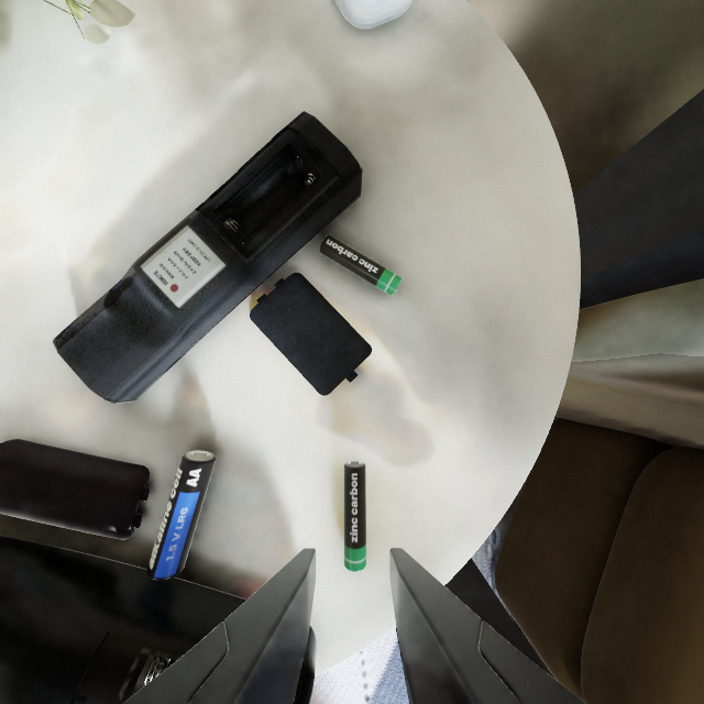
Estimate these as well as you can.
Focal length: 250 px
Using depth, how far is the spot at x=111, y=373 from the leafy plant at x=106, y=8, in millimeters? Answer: About 177 mm.
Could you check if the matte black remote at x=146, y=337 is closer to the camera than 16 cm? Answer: Yes.
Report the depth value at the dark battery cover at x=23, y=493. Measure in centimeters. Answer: About 10.8 cm.
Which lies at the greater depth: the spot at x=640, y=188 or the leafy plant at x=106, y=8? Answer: The spot at x=640, y=188.
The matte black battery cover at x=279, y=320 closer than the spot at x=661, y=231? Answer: Yes.
